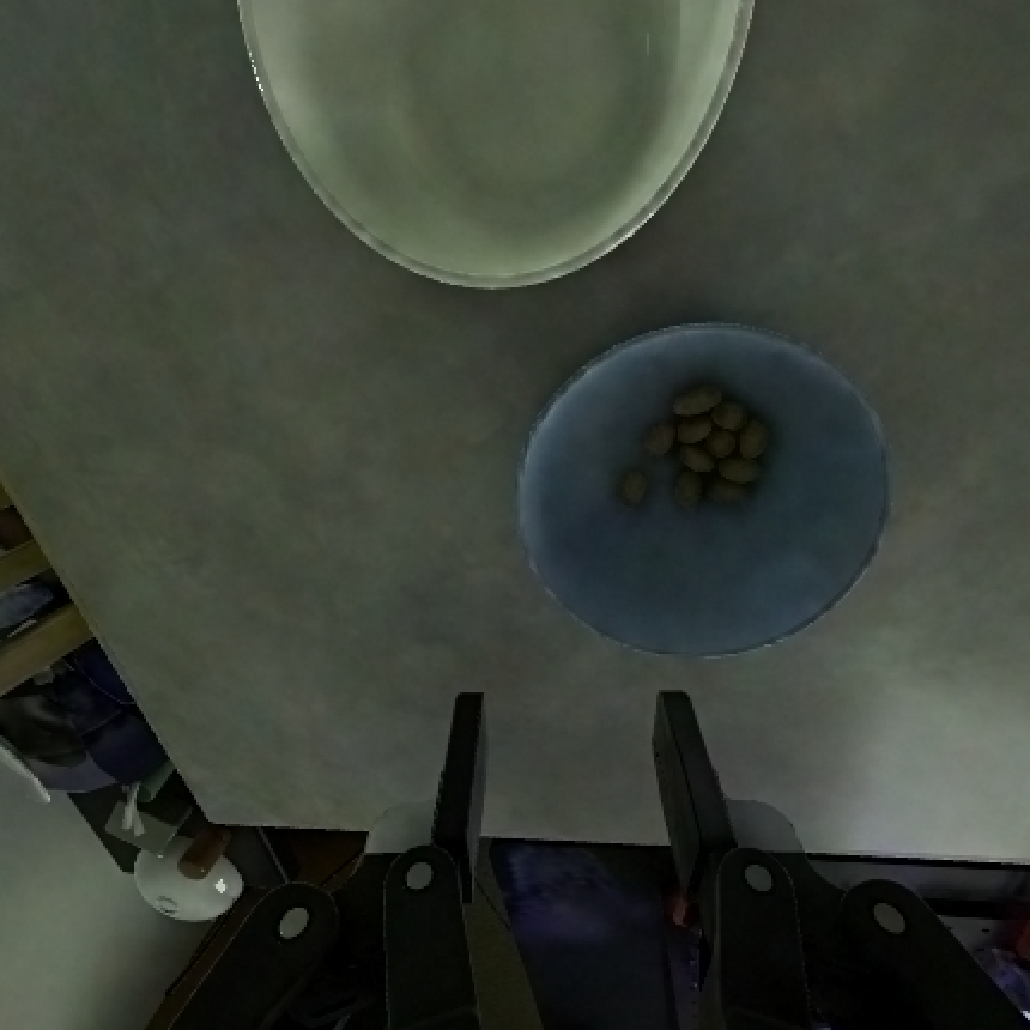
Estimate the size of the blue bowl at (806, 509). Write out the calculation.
Actual size ~ 15.1 cm
Edges: (515, 491), (893, 491)
Apparent size = 893 - 515 = 378 px
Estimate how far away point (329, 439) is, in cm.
32.2
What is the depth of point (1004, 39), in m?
0.202
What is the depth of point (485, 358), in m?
0.286
